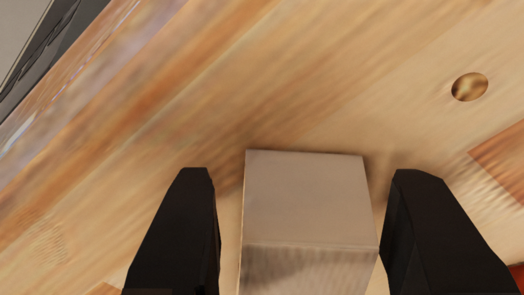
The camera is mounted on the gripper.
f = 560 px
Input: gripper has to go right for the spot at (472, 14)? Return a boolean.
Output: true
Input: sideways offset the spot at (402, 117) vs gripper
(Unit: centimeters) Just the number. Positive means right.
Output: +2.3
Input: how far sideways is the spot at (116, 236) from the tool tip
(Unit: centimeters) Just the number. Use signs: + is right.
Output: -5.1
